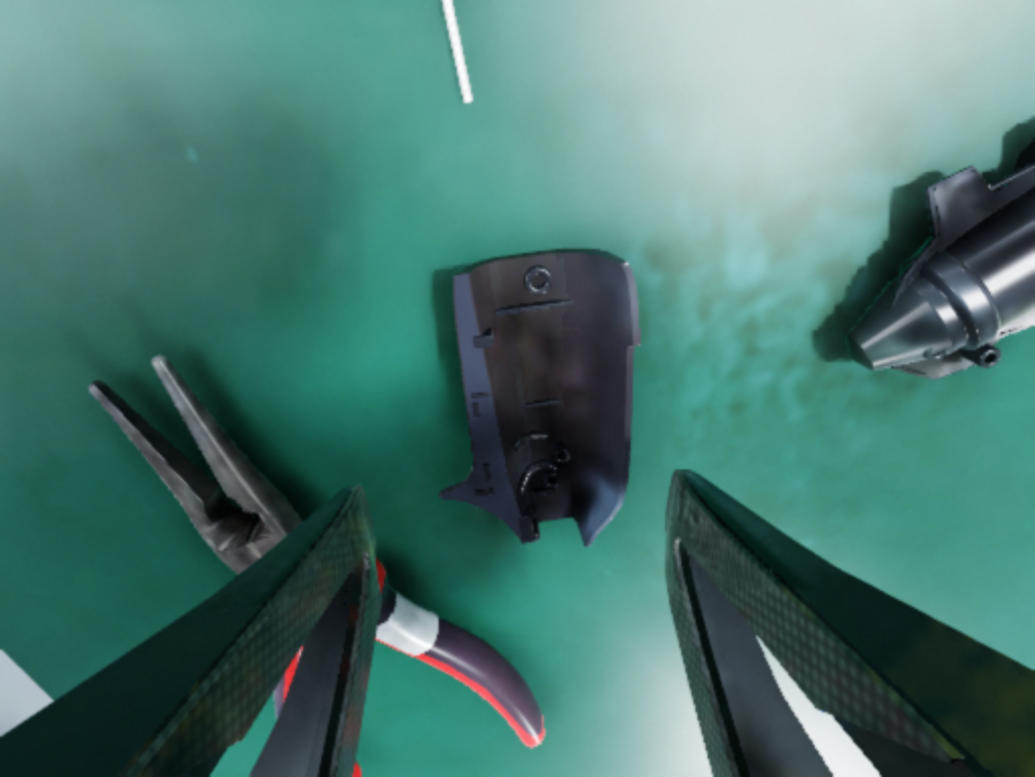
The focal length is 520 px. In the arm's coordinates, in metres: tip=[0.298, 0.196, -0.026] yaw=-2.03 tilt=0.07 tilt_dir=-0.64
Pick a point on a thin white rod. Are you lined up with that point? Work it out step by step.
Thin white rod: pixel (451, 29)
Spot straight below the gripper: (509, 425)
Offset right in the image ≈ -0.007 m
Offset up in the image ≈ 0.078 m
Image right, in the arm's axes = (cos(yaw), sin(yaw)) = (cos(-2.03), sin(-2.03)) = (-0.443, -0.896)
Image up, in the arm's axes = (-sin(yaw), cos(yaw)) = (0.896, -0.443)
Move = offset right * image right + offset up * image up = -0.007 * (-0.443, -0.896) + 0.078 * (0.896, -0.443) = (0.073, -0.028) m
Target = tip + move = (0.298, 0.196) + (0.073, -0.028) = (0.371, 0.168) m
Length of the move = sqrt(0.073^2 + (-0.028)^2) = 0.078 m
Lined up (within 0.02 m)? 0.078 >= 0.02, so no
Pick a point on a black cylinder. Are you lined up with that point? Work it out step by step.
Black cylinder: pixel (993, 272)
Spot straight below the gripper: (509, 425)
Offset right in the image ≈ 0.095 m
Offset up in the image ≈ 0.035 m
Image right, in the arm's axes = (cos(yaw), sin(yaw)) = (cos(-2.03), sin(-2.03)) = (-0.443, -0.896)
Image up, in the arm's axes = (-sin(yaw), cos(yaw)) = (0.896, -0.443)
Move = offset right * image right + offset up * image up = 0.095 * (-0.443, -0.896) + 0.035 * (0.896, -0.443) = (-0.011, -0.101) m
Target = tip + move = (0.298, 0.196) + (-0.011, -0.101) = (0.287, 0.095) m
Length of the move = sqrt((-0.011)^2 + (-0.101)^2) = 0.102 m
Lined up (within 0.02 m)? 0.102 >= 0.02, so no
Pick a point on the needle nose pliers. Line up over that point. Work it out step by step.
Needle nose pliers: pixel (255, 494)
Spot straight below the gripper: (509, 425)
Offset right in the image ≈ -0.061 m
Offset up in the image ≈ -0.014 m
Image right, in the arm's axes = (cos(yaw), sin(yaw)) = (cos(-2.03), sin(-2.03)) = (-0.443, -0.896)
Image up, in the arm's axes = (-sin(yaw), cos(yaw)) = (0.896, -0.443)
Move = offset right * image right + offset up * image up = -0.061 * (-0.443, -0.896) + (-0.014) * (0.896, -0.443) = (0.014, 0.061) m
Target = tip + move = (0.298, 0.196) + (0.014, 0.061) = (0.312, 0.257) m
Length of the move = sqrt(0.014^2 + 0.061^2) = 0.063 m
Lined up before moving (within 0.02 m)? 0.063 >= 0.02, so no
